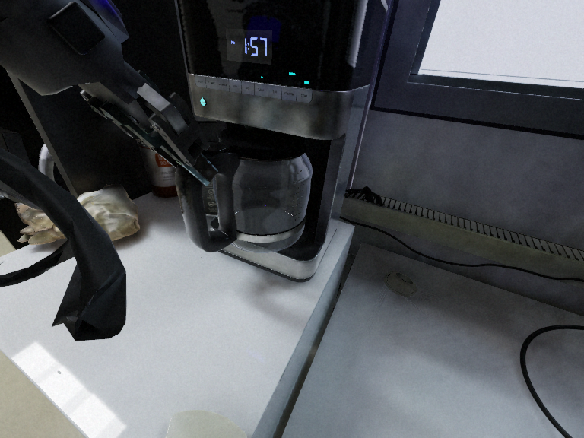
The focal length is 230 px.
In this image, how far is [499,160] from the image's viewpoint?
475mm

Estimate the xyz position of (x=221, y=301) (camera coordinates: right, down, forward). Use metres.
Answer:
(-0.101, 0.119, 0.338)

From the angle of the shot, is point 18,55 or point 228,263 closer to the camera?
point 18,55

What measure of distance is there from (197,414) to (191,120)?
26.3 cm

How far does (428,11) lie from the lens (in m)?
0.42

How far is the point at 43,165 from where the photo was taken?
470 millimetres

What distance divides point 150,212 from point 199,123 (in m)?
0.23

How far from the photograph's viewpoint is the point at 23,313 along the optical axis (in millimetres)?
302

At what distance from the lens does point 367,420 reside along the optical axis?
0.34 metres

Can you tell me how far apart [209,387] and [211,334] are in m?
0.06

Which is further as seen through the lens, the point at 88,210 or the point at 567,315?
the point at 567,315

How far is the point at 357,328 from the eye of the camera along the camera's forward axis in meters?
0.46

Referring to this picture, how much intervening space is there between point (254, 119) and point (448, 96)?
412 millimetres

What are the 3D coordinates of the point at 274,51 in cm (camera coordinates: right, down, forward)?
(-1.7, -15.9, 22.2)

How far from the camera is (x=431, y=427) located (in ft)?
1.12

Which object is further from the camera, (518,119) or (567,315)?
(567,315)

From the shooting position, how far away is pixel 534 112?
412mm
